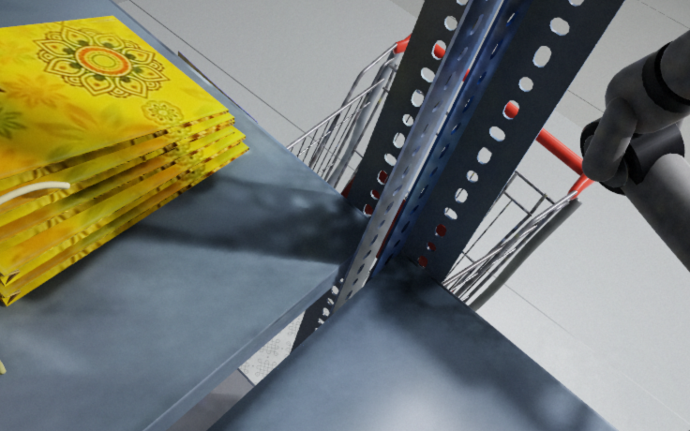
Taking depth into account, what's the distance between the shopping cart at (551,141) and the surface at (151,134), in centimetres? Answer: 88
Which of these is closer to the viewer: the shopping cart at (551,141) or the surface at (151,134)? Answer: surface at (151,134)
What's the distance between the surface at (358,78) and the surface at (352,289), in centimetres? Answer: 76
